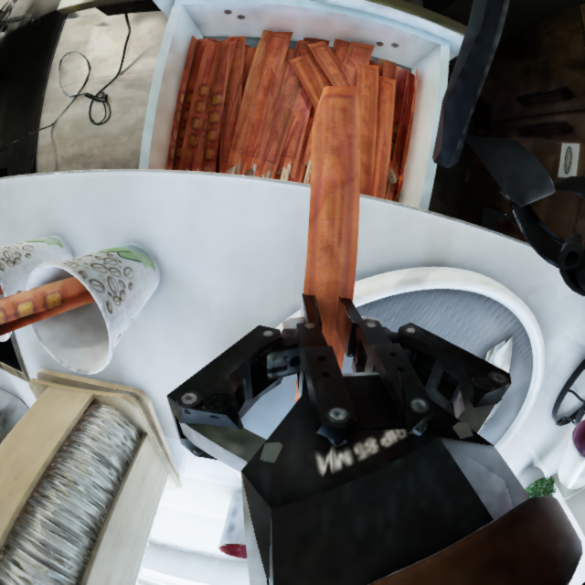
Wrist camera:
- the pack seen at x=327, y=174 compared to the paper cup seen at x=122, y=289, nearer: The pack.
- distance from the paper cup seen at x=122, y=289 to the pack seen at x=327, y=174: 16.3 cm.
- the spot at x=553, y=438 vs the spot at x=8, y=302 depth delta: 27.7 cm.
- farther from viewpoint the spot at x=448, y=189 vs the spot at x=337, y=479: The spot at x=448, y=189.
